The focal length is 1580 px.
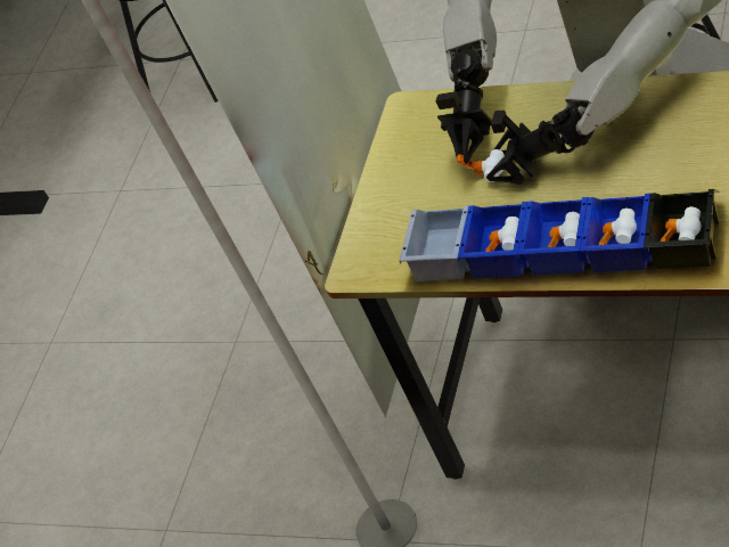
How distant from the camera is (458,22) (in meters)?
3.39

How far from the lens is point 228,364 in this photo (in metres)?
4.27

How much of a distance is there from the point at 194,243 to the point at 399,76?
82.2 cm

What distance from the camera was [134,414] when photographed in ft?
13.97

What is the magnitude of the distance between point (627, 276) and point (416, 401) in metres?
0.71

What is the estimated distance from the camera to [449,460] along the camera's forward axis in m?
3.71

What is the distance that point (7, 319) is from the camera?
4.68 metres

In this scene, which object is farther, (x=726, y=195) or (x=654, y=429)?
(x=654, y=429)

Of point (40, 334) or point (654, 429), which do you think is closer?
point (654, 429)

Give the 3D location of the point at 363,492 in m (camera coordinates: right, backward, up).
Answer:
(-0.001, -3.620, -0.502)

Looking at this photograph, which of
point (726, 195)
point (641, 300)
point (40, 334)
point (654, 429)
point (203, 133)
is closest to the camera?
point (726, 195)

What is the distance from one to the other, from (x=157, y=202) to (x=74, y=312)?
0.45 metres

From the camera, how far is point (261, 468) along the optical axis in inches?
157.12

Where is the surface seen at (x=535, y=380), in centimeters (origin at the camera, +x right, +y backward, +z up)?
(42.2, -389.9, -26.2)

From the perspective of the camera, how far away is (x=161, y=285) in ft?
14.99

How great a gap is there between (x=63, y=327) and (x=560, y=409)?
5.115ft

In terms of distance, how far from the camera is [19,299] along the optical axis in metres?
4.73
